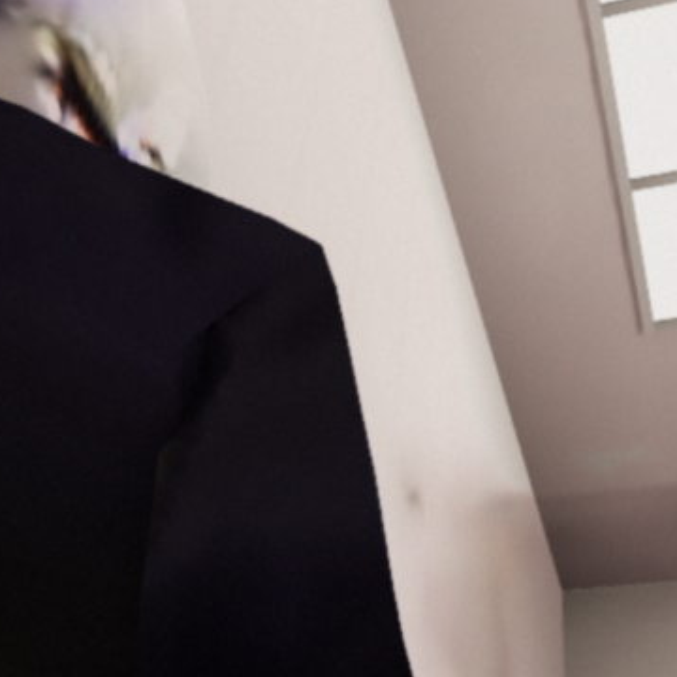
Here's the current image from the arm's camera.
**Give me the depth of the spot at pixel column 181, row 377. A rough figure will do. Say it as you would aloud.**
thirteen centimetres

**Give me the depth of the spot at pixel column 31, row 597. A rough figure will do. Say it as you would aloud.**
eighteen centimetres

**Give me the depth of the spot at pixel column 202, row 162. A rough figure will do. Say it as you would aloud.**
one hundred sixty-one centimetres

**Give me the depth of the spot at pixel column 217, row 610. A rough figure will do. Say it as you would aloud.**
eleven centimetres

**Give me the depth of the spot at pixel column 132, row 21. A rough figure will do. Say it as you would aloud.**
one hundred forty-two centimetres

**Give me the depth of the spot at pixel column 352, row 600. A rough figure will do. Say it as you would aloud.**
twelve centimetres

